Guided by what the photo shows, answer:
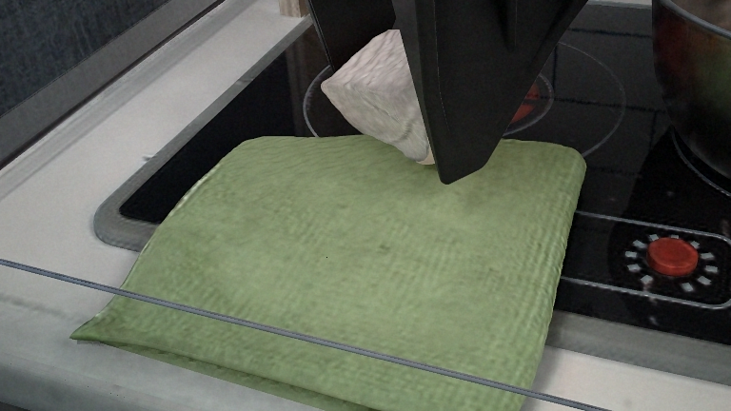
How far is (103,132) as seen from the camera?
29.7 cm

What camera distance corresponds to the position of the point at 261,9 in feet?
1.240

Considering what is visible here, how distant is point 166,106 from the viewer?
1.018 ft

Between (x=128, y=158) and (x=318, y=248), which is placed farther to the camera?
(x=128, y=158)

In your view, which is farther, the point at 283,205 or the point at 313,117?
the point at 313,117

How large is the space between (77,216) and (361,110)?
9.1 cm

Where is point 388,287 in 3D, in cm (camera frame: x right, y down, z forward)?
(0.5, 1.9, 20.0)

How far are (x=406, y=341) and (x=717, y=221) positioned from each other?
0.096 m

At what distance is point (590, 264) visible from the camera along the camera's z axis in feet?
0.710

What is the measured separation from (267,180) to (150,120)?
8.1 cm

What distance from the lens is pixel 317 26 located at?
0.263m

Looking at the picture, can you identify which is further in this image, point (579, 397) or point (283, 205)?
point (283, 205)

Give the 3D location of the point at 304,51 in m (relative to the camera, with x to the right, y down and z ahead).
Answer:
(-0.024, -0.059, 0.330)

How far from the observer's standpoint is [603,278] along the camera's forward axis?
21.2 centimetres

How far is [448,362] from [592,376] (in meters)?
0.034

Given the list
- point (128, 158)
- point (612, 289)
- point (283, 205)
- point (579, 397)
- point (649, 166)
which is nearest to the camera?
point (579, 397)

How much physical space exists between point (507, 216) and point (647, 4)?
0.181 metres

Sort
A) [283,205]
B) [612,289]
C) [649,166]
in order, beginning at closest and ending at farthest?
1. [612,289]
2. [283,205]
3. [649,166]

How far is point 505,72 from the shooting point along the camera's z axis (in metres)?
0.201

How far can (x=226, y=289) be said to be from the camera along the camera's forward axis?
20.9cm

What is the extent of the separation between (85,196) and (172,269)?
0.065 meters

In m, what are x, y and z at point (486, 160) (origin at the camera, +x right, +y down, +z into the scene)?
(0.030, -0.011, 0.213)

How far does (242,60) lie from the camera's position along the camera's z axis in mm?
337
